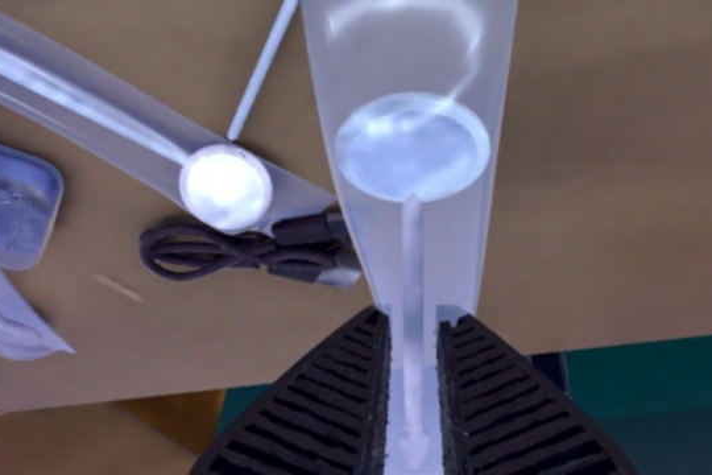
The white swab is on the left or the right of the end effector? left
left shift needed to align gripper with the dental mirror at (44, 82)? (yes/no) yes
Along the gripper's pointing direction, would the dental mirror at (44, 82) lie beyond a 4.1 centimetres advance? (yes/no) no
